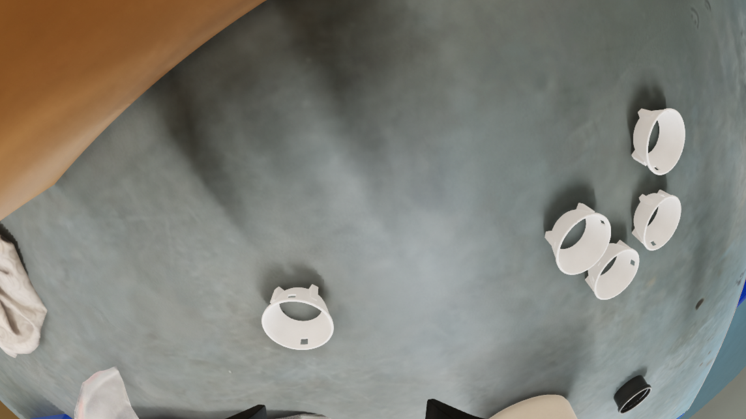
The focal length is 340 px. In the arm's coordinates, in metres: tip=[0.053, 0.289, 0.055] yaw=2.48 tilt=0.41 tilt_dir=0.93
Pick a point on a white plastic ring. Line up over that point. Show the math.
White plastic ring: at (297, 330)
Where the gripper would land: (346, 297)
Error right in the picture ≈ -0.029 m
Error up in the picture ≈ -0.020 m
Picture right, in the arm's axes = (cos(yaw), sin(yaw)) = (cos(2.48), sin(2.48)) = (-0.789, 0.614)
Picture up, in the arm's axes = (-sin(yaw), cos(yaw)) = (-0.614, -0.789)
Move = error right * picture right + error up * picture up = -0.029 * (-0.789, 0.614) + (-0.020) * (-0.614, -0.789) = (0.035, -0.002) m
Goal = tip + move = (0.053, 0.289) + (0.035, -0.002) = (0.088, 0.287) m
Distance to move = sqrt(0.035^2 + (-0.002)^2) = 0.035 m
Lined up before moving (within 0.02 m)? 0.035 >= 0.02, so no
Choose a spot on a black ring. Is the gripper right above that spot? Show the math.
Black ring: at (639, 385)
Where the gripper would land: (346, 297)
Error right in the picture ≈ 0.317 m
Error up in the picture ≈ -0.159 m
Picture right, in the arm's axes = (cos(yaw), sin(yaw)) = (cos(2.48), sin(2.48)) = (-0.789, 0.614)
Picture up, in the arm's axes = (-sin(yaw), cos(yaw)) = (-0.614, -0.789)
Move = error right * picture right + error up * picture up = 0.317 * (-0.789, 0.614) + (-0.159) * (-0.614, -0.789) = (-0.152, 0.320) m
Goal = tip + move = (0.053, 0.289) + (-0.152, 0.320) = (-0.099, 0.609) m
Distance to move = sqrt((-0.152)^2 + 0.320^2) = 0.354 m
Lined up (within 0.02 m)? 0.354 >= 0.02, so no
